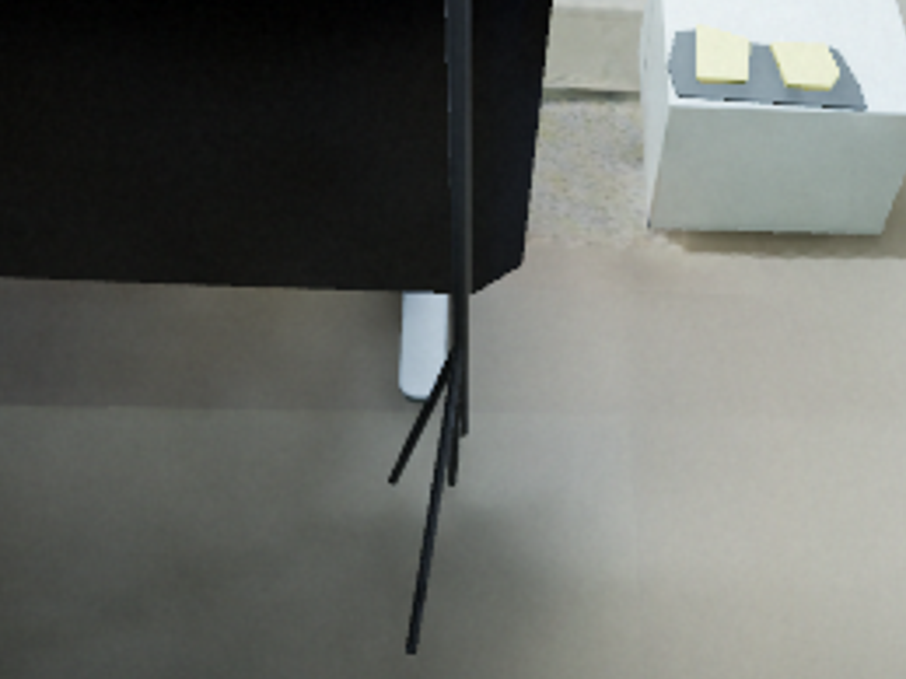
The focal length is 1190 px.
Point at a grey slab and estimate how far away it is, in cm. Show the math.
Position in the image: (743, 75)
Edges: (668, 60), (853, 73)
Size in the image = sqrt((853 - 668)^2 + (73 - 60)^2) = 185 px
Physical size ≈ 31.9 cm
Distance = focal length * physical size / size in the image = 1190 * 31.9 / 185 = 205.2 cm
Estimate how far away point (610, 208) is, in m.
2.222
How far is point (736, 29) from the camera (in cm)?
208.3
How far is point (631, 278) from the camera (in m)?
2.125
